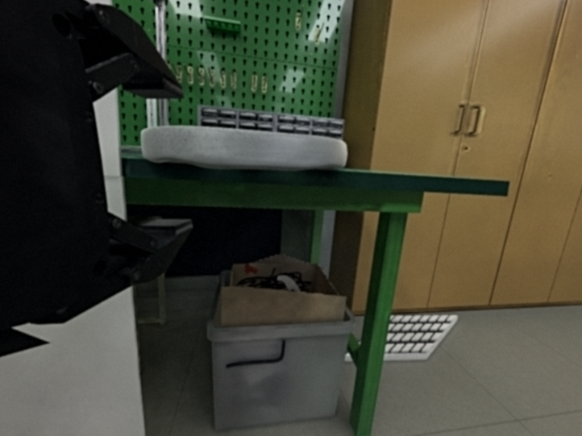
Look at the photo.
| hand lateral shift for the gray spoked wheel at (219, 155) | right by 0.9 cm |
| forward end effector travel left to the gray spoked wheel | 5.4 cm |
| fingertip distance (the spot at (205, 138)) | 5.7 cm |
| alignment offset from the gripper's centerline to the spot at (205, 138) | left by 0.3 cm, up by 2.3 cm |
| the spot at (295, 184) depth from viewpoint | 31.9 cm |
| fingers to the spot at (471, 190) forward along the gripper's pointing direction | 24.4 cm |
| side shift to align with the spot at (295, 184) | right by 7.7 cm |
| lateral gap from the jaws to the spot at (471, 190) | right by 37.0 cm |
